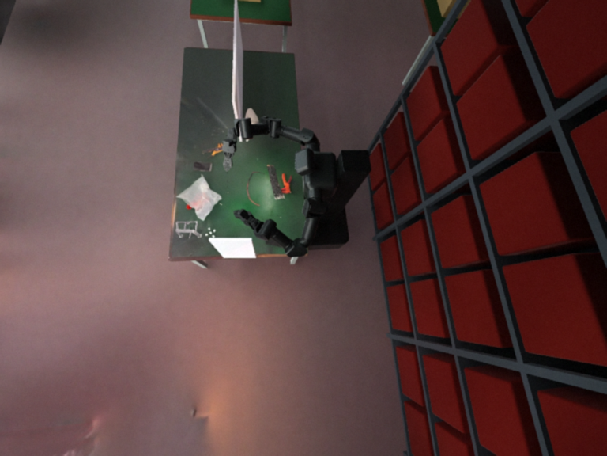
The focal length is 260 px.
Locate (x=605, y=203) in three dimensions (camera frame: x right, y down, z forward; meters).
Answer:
(1.040, -0.086, 0.897)

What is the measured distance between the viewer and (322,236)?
2502 millimetres

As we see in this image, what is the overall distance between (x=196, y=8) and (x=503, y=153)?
9.820 ft

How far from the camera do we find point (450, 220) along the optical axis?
5.480 feet

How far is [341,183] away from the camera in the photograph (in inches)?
67.71

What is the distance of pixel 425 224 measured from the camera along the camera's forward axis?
2.00 metres

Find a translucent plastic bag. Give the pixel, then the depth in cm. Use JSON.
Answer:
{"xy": [199, 201], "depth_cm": 192.0}

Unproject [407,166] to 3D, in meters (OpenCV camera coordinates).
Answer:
(0.862, -0.508, 2.162)

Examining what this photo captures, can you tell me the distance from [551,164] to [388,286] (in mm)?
1710

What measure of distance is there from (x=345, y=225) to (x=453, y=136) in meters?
1.18

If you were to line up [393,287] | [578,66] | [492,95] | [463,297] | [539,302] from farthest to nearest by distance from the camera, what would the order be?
1. [393,287]
2. [463,297]
3. [492,95]
4. [539,302]
5. [578,66]

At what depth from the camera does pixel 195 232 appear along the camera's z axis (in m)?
1.83

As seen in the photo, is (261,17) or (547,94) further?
(261,17)

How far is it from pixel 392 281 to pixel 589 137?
192.4 centimetres

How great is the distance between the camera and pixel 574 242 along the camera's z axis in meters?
1.08

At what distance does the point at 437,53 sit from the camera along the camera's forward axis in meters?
1.72

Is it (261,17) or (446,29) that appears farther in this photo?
(261,17)

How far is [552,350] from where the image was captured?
1.08 metres
